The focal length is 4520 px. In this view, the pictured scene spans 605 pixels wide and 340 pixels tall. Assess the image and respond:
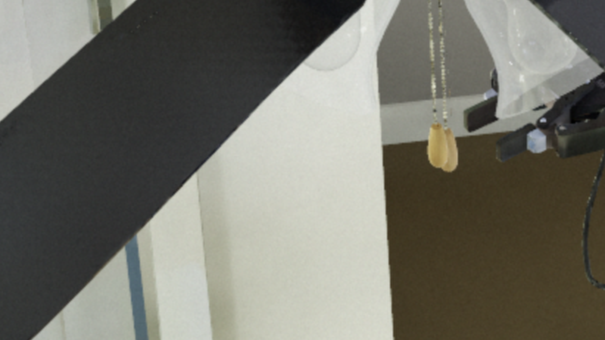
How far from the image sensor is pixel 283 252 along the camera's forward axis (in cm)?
546.7

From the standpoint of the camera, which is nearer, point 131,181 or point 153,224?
point 131,181

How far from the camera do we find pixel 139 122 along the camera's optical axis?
3.337 meters

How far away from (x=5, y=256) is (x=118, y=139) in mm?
137

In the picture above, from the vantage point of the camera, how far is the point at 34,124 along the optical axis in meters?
3.329

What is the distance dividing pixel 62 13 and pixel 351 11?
6.025 ft

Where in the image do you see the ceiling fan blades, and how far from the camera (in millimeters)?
(143,97), 3352 millimeters

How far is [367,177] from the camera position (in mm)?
5400

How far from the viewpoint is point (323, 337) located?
5.570 metres

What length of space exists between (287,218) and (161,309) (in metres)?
0.197

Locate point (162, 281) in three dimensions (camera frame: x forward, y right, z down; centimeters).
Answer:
(545.5, -16.9, 13.5)

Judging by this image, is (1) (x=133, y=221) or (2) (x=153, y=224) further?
(2) (x=153, y=224)

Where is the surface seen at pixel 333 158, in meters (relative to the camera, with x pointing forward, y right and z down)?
(5.374, 0.037, -0.014)

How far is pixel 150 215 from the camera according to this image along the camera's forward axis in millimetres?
3284

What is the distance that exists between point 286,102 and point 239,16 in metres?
1.901

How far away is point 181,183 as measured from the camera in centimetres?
330.5

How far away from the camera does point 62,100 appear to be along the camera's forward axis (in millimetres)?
3344
